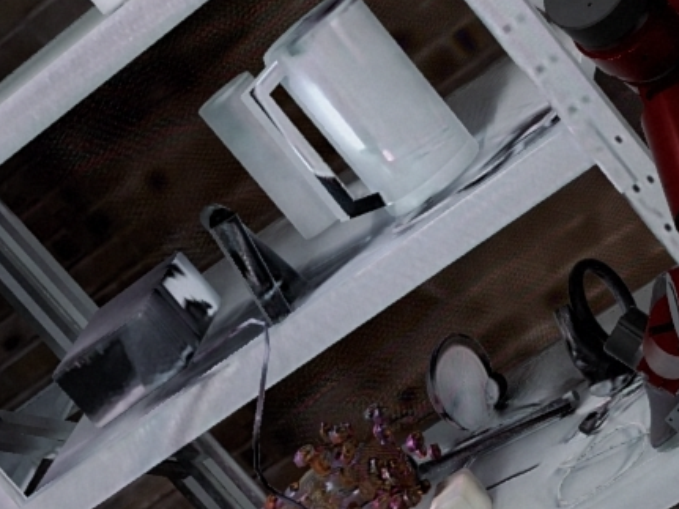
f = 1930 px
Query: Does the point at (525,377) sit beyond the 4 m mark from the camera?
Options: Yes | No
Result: No
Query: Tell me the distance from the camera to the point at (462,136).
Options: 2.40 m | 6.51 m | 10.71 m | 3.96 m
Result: 2.40 m
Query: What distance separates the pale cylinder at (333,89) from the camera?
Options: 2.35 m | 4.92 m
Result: 2.35 m
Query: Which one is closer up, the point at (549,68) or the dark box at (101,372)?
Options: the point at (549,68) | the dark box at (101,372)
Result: the point at (549,68)
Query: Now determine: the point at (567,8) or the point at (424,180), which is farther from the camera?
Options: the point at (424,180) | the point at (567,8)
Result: the point at (424,180)
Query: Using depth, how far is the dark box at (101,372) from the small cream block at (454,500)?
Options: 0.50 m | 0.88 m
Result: 0.50 m
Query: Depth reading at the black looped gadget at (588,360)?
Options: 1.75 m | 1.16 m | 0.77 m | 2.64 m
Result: 2.64 m
